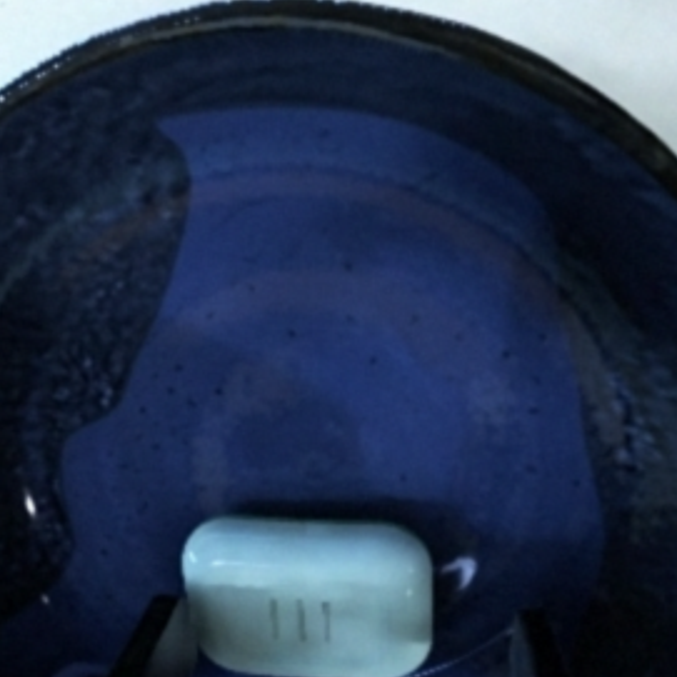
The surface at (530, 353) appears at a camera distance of 13.0 cm.
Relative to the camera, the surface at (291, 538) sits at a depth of 13.2 cm.
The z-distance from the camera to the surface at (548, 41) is 13.1 cm.
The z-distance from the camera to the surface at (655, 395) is 11.4 cm.
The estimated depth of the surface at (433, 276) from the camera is 12.8 cm.
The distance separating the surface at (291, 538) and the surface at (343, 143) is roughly 8.6 cm.
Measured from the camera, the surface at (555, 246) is 11.3 cm away.
